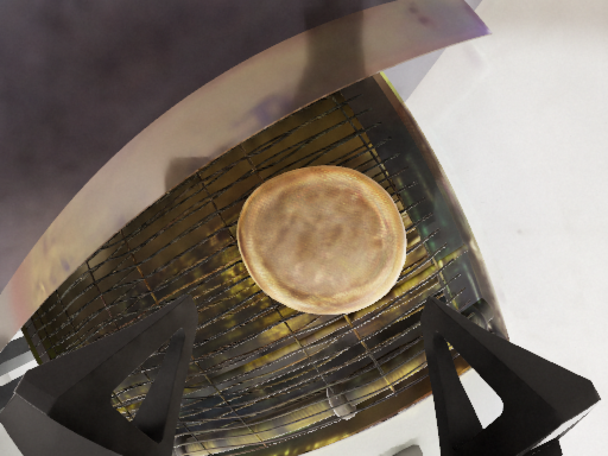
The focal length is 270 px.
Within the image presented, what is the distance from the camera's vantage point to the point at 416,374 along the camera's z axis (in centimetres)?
21.6

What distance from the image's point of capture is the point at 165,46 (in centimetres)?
7.9

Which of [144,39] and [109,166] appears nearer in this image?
[144,39]

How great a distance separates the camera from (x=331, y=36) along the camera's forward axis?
0.370ft

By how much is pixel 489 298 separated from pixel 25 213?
330mm

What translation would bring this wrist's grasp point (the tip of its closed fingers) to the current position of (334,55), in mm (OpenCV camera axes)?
(13, -117, 5)

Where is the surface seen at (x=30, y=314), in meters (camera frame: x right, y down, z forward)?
(-0.219, 0.069, 0.133)

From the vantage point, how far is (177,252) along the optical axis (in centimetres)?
23.3

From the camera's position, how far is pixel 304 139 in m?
0.219

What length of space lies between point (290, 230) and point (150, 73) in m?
0.121

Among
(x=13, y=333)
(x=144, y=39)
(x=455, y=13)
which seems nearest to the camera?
(x=144, y=39)

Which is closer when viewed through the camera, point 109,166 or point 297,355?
point 109,166

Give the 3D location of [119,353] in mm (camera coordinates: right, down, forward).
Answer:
(-51, 35, 58)

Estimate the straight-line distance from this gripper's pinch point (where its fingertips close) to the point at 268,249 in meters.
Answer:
0.074

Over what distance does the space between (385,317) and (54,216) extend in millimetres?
275

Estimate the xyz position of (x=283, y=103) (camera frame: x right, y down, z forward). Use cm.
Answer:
(-0.9, -5.6, 11.5)

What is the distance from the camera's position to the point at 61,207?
12.2 cm

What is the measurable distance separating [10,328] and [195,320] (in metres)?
0.231

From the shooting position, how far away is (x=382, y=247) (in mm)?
174

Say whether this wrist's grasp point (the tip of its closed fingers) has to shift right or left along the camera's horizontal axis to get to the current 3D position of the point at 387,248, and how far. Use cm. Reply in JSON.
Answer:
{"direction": "right", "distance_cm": 5.3}

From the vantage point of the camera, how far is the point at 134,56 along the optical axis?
0.240 ft

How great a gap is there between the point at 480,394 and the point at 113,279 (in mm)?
381

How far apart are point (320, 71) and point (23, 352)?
85.0 cm

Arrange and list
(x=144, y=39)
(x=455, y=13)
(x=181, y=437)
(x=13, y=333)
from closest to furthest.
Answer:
(x=144, y=39), (x=455, y=13), (x=13, y=333), (x=181, y=437)

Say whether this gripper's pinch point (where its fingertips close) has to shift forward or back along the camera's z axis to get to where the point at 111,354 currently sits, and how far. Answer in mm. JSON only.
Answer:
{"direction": "back", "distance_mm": 53}

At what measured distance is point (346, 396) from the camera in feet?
0.638

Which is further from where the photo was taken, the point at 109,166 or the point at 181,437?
the point at 181,437
